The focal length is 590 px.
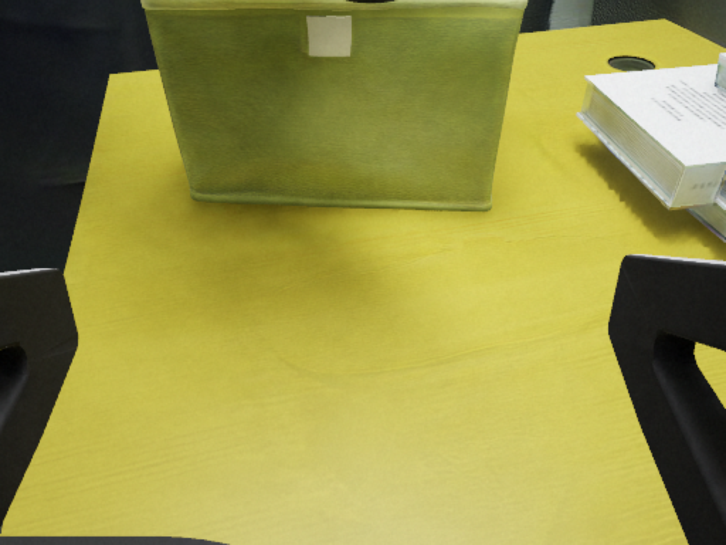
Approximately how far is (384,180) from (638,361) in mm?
404

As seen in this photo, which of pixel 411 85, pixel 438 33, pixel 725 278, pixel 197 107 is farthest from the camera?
pixel 197 107

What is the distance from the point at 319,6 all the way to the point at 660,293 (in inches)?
14.94

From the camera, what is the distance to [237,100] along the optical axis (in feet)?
1.50

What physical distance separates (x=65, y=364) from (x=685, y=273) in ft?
0.30

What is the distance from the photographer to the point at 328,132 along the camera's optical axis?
0.46 metres

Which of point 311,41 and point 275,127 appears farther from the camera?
point 275,127

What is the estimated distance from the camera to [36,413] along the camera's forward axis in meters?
0.09

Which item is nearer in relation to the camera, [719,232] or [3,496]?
[3,496]

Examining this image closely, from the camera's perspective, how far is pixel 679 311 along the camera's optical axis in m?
0.08

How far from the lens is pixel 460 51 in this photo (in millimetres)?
413

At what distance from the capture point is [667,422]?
0.08m

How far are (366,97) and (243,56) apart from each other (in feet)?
0.31

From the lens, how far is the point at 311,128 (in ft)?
1.50

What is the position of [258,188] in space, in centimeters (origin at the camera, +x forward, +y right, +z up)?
(49.8, -8.7, 7.1)

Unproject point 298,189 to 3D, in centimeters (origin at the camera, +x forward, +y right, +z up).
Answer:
(49.2, -5.3, 6.9)

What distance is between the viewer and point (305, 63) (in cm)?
43.7
